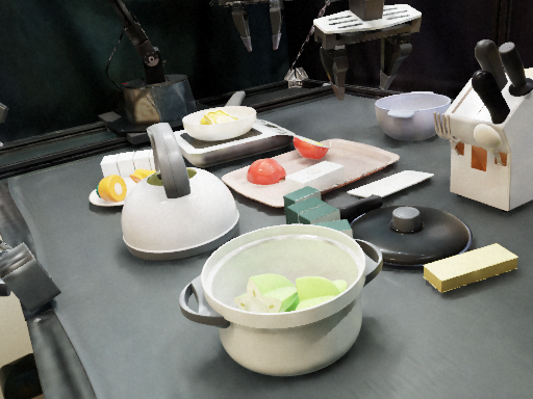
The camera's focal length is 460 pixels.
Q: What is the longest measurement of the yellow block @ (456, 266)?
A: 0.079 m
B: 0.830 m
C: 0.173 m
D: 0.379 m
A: A
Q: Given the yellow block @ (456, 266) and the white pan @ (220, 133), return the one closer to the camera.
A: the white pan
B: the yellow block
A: B
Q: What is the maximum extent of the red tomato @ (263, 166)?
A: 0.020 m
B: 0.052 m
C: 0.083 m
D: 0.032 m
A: B
